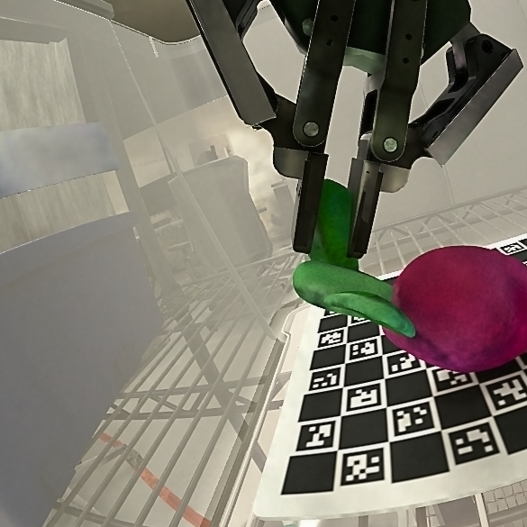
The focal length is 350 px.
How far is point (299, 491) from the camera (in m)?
0.11
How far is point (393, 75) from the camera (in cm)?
10.3
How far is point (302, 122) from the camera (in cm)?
11.1
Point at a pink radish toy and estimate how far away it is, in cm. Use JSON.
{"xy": [428, 301], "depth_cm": 10.9}
